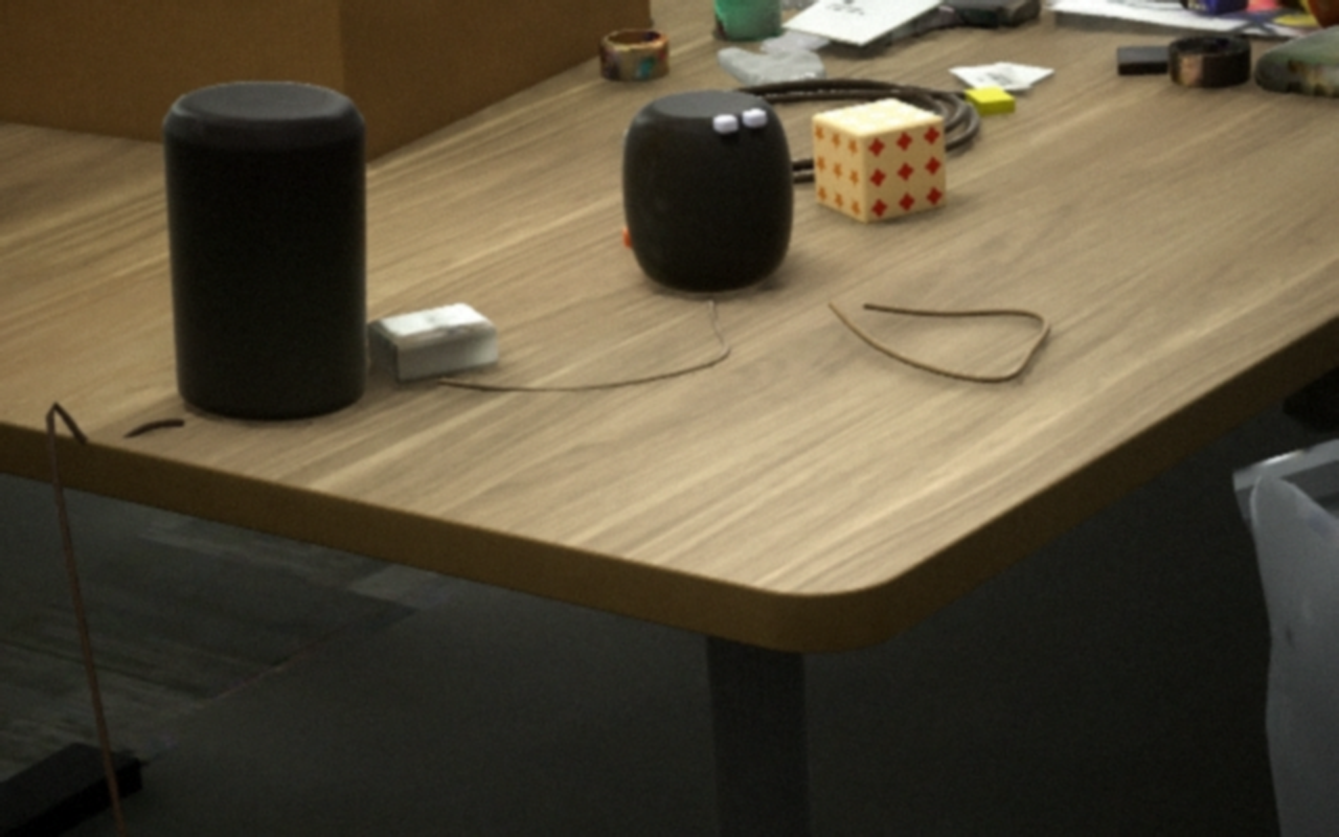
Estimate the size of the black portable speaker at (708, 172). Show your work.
Physical size ≈ 11.5 cm
Endpoints: (708, 90), (708, 295)
Size in pixels = 295 - 90 = 205 px
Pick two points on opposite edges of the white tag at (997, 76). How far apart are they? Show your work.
Physical size ≈ 5.9 cm
Endpoints: (958, 76), (1049, 76)
Size in pixels = 1049 - 958 = 91 px
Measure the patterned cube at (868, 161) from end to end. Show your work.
Physical size ≈ 7.9 cm
Endpoints: (813, 165), (945, 156)
Size in pixels = √((945 - 813)² + (165 - 156)²) = 132 px
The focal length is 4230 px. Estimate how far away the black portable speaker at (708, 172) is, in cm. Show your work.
Distance = focal length · physical size / size in pixels = 4230 · 11.5 / 205 = 237.3 cm
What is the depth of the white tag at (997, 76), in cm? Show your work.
Distance = focal length · physical size / size in pixels = 4230 · 5.9 / 91 = 274.3 cm
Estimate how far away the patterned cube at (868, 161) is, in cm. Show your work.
Distance = focal length · physical size / size in pixels = 4230 · 7.9 / 132 = 253.2 cm
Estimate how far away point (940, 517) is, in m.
2.01
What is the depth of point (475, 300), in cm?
237.1
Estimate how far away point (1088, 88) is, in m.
2.72
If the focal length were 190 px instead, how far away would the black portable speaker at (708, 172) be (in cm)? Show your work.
Distance = focal length · physical size / size in pixels = 190 · 11.5 / 205 = 10.7 cm
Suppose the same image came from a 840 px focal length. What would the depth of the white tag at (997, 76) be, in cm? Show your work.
Distance = focal length · physical size / size in pixels = 840 · 5.9 / 91 = 54.5 cm
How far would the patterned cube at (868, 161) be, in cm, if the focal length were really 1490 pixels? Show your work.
Distance = focal length · physical size / size in pixels = 1490 · 7.9 / 132 = 89.2 cm
